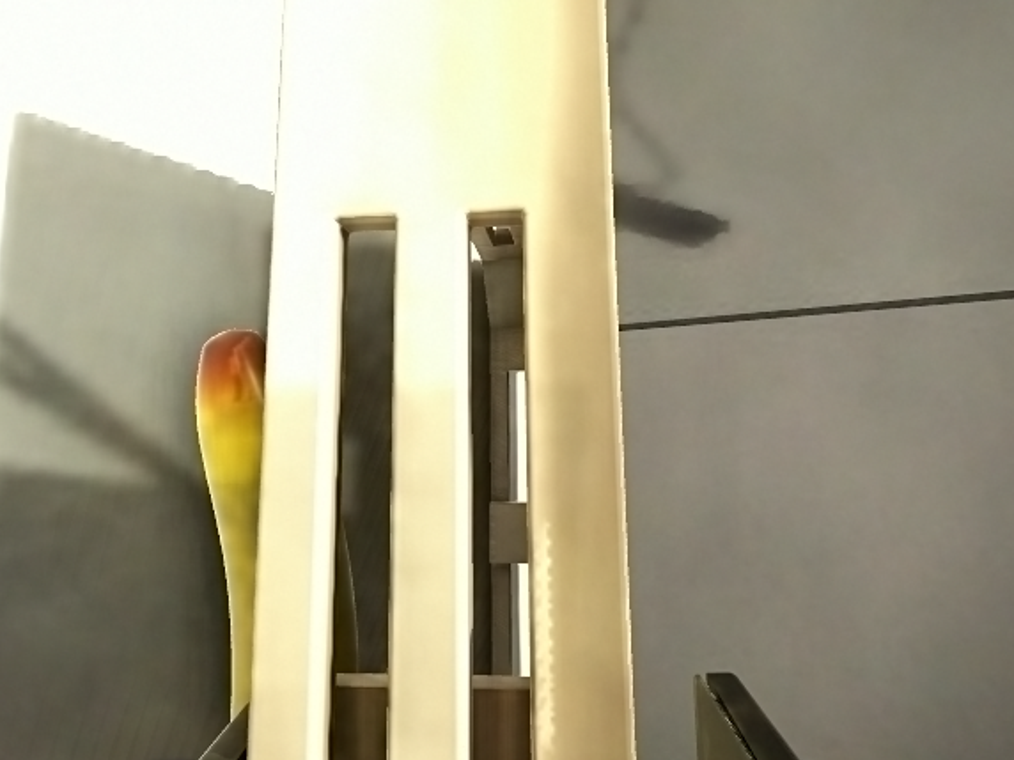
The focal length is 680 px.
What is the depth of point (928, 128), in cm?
94.3
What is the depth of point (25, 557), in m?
0.160
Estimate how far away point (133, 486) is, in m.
0.186
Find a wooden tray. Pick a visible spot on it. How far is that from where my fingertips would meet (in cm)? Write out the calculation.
Where the fingertips would meet: pixel (505, 704), depth ~ 13.2 cm
Wooden tray: pixel (506, 124), depth ~ 10.4 cm
Forward = object depth - fingertip depth = 10.4 - 13.2 = -2.8 cm
Right of the fingertips ~ 0.1 cm
Down from the fingertips ~ -10.6 cm
Distance = sqrt(forward**2 + right**2 + down**2) = sqrt((-2.8)**2 + 0.1**2 + (-10.6)**2) = 11.0 cm
